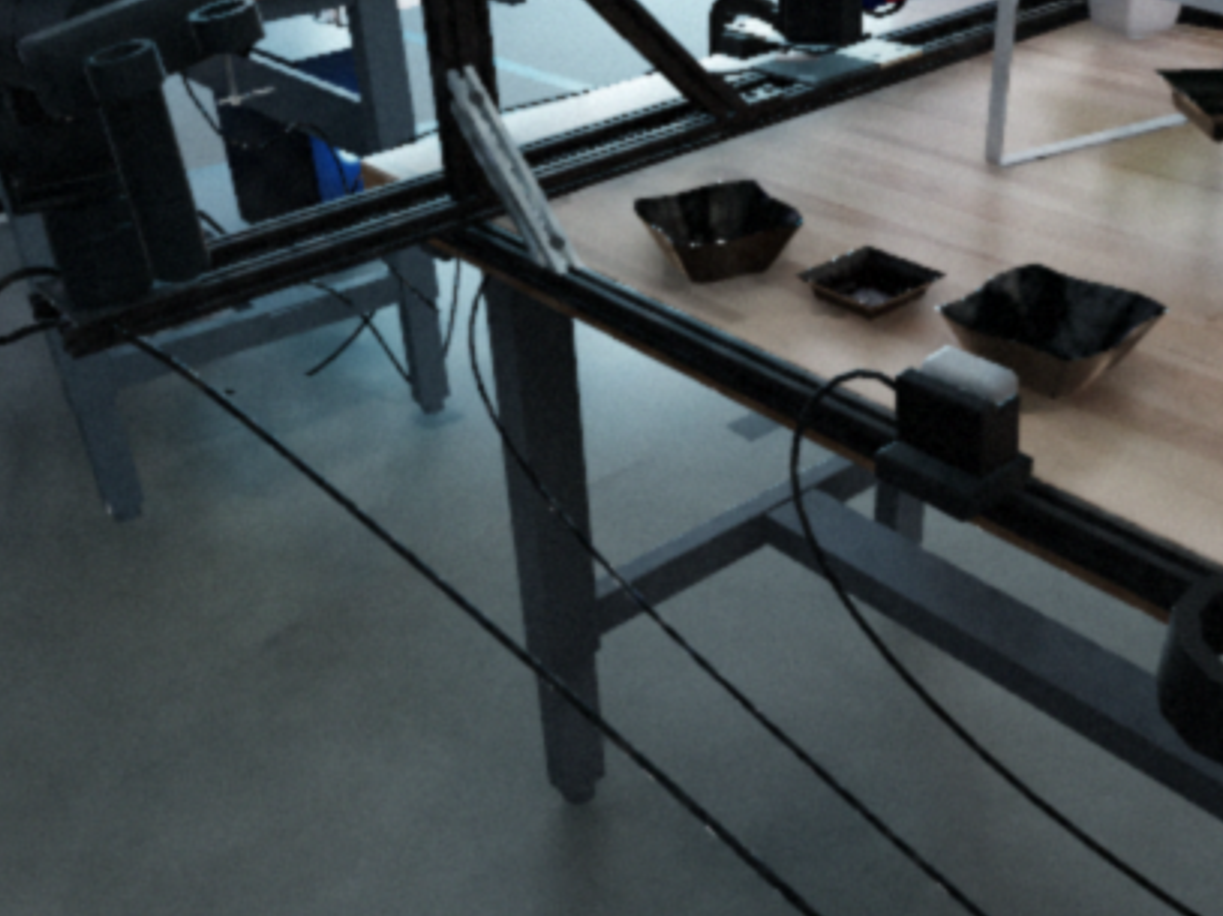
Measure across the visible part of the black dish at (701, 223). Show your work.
True size: about 8.9 cm
Opposite edges: (658, 244), (800, 216)
Size in the image = sqrt((800 - 658)^2 + (244 - 216)^2) = 145 px
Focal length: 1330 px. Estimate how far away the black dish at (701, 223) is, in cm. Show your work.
Distance from the camera = focal length * true size / size in the image = 1330 * 8.9 / 145 = 81.6 cm
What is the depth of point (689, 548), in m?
1.438
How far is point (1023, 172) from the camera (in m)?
0.943
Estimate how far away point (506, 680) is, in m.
1.676
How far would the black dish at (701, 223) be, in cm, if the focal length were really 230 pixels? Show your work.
Distance from the camera = focal length * true size / size in the image = 230 * 8.9 / 145 = 14.1 cm
